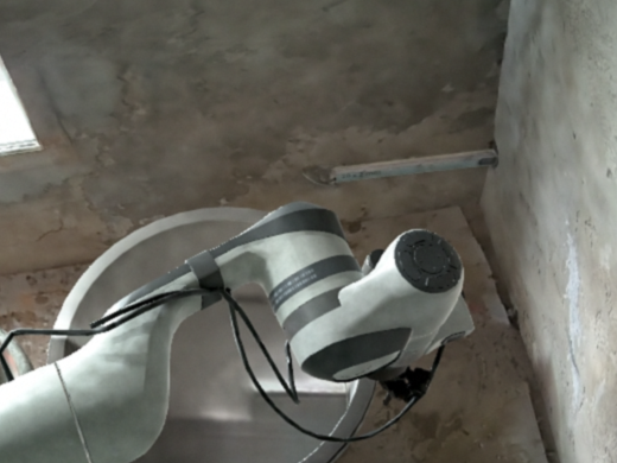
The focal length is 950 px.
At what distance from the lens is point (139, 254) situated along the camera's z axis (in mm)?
1433

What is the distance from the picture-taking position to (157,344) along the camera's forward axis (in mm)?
854

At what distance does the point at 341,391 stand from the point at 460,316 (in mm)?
503

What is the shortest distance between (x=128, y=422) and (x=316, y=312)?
0.650 feet

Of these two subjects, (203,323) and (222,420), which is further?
(203,323)

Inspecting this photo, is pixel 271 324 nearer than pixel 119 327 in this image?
No

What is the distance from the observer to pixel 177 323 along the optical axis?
2.979 ft

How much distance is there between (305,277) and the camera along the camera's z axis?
896mm

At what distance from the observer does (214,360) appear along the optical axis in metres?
1.534

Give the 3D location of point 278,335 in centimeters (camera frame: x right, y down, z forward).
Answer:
(-5.0, 17.1, 155.3)

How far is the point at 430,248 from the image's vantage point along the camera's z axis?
89.2 centimetres

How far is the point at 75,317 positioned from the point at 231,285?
1.662ft

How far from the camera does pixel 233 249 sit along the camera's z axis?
3.006ft

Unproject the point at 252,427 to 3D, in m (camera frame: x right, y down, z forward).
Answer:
(-0.088, 0.306, 1.468)

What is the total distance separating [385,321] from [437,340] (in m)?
0.140

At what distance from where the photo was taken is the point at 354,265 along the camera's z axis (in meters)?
0.920

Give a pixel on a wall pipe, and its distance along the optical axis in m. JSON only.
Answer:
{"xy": [385, 171], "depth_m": 1.514}

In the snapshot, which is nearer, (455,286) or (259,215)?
(455,286)
